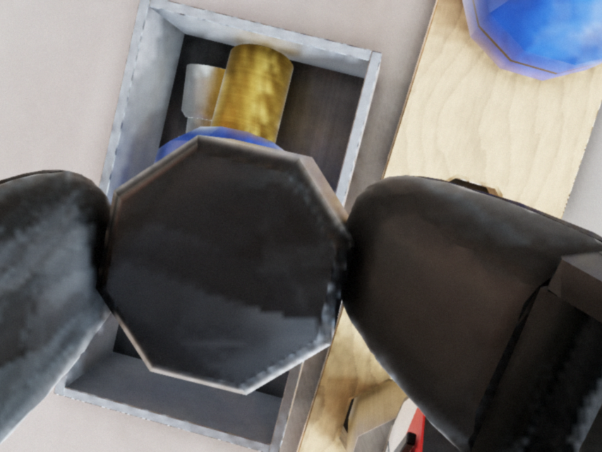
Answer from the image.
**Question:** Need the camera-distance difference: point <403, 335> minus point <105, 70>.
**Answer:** -166 mm.

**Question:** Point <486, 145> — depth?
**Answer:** 203 mm.

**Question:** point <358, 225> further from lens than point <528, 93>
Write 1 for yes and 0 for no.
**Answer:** 0

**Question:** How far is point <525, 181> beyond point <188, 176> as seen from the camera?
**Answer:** 130 mm.

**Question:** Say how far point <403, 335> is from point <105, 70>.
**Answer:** 195 mm.

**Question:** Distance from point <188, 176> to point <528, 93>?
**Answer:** 155 mm.

